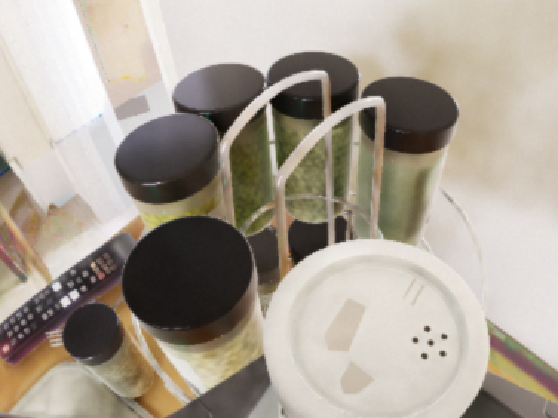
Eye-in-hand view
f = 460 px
Of the point at [144, 261] and the white salt shaker at [353, 316], which sits deeper in the scene? -> the point at [144, 261]
So which is further, the point at [218, 252] or the point at [328, 266]? -> the point at [218, 252]
What's the additional depth of the point at [0, 94] compared with the point at [448, 406]? -> 125.1 cm
